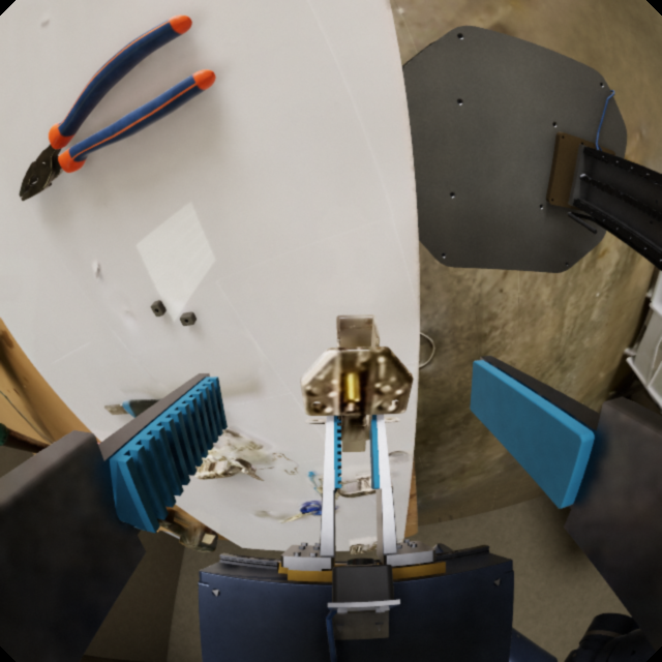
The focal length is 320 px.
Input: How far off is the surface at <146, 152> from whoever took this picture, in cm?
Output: 16.7 centimetres
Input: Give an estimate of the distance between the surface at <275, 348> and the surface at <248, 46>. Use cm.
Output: 23.6 centimetres
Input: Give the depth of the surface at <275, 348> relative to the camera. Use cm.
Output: 27.6 centimetres
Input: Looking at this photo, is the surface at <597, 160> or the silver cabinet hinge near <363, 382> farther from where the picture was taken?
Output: the surface at <597, 160>
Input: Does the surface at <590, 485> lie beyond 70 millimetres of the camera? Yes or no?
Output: no
